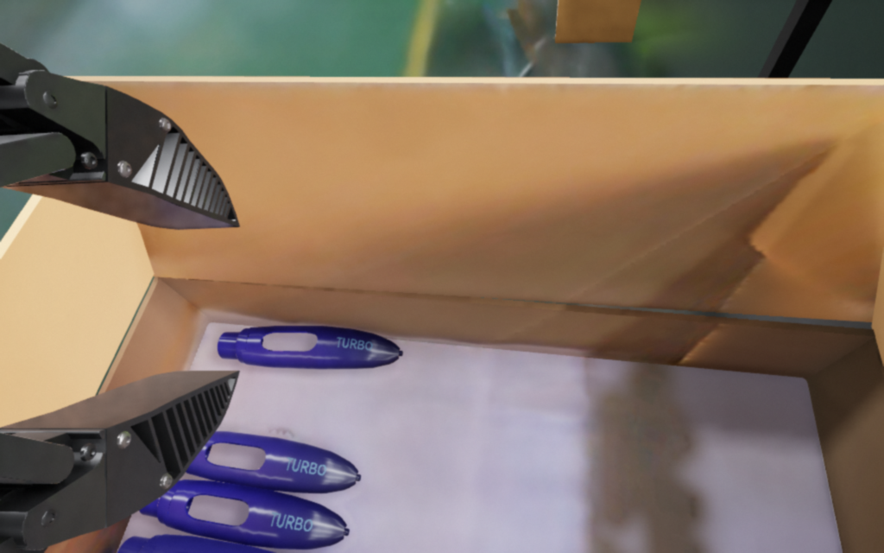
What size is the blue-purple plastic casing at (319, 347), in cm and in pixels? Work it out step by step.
Physical span: about 16.0 cm
Edge pixels: (217, 347), (399, 347)
Span in pixels = 399 - 217 = 182 px
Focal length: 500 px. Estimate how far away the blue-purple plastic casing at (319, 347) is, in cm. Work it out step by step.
Depth = focal length * physical span / span in pixels = 500 * 16.0 / 182 = 44.0 cm
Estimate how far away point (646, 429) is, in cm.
38.4
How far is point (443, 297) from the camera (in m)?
0.373
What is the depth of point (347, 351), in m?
0.423
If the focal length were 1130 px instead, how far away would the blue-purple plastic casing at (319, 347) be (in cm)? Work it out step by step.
Depth = focal length * physical span / span in pixels = 1130 * 16.0 / 182 = 99.3 cm
